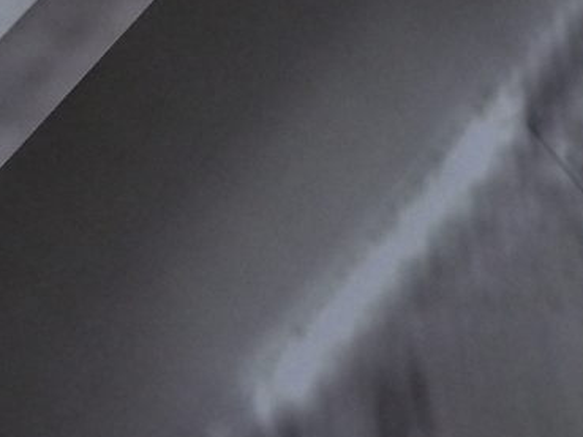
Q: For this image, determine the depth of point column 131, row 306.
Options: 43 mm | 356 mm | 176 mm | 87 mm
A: 176 mm
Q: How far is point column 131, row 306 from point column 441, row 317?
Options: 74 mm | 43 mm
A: 43 mm
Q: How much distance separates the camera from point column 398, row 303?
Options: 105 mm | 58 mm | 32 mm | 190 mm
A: 190 mm
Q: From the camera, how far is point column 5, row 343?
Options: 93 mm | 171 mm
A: 171 mm
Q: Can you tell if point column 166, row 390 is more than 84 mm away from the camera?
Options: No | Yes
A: Yes
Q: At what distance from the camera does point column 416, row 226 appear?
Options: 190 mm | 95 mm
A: 190 mm
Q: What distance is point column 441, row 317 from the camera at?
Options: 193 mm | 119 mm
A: 193 mm
